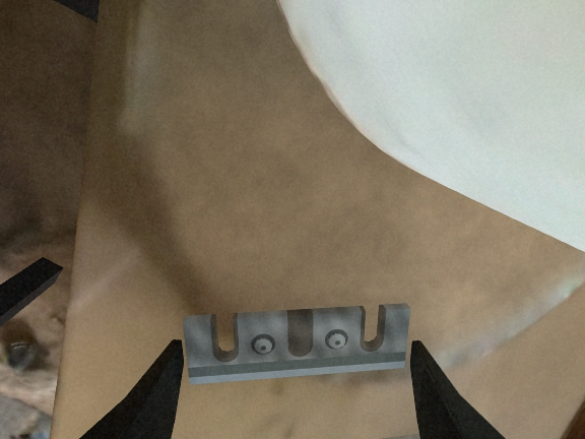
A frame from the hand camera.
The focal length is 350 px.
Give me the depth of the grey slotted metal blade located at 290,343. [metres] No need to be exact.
Somewhere near 0.13m.
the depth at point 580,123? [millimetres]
I'd estimate 24mm.
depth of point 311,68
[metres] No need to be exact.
0.10m or so.
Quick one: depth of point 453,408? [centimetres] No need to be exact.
10cm.
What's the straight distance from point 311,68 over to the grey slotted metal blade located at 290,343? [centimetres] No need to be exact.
Estimated: 10cm.
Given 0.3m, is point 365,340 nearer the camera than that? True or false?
True
